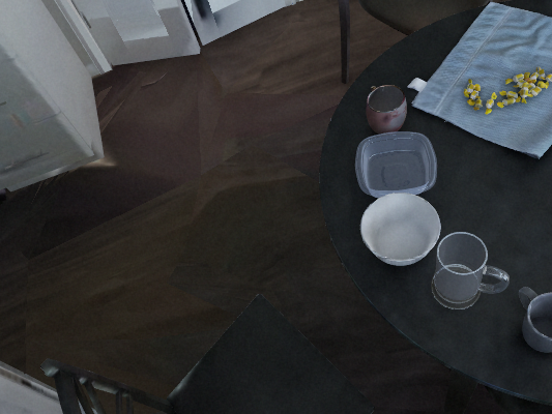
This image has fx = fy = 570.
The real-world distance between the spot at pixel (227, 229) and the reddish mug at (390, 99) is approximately 3.4 feet.
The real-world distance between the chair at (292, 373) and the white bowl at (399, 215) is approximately 1.7 feet.
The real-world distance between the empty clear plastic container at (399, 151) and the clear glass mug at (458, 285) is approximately 1.3 feet.
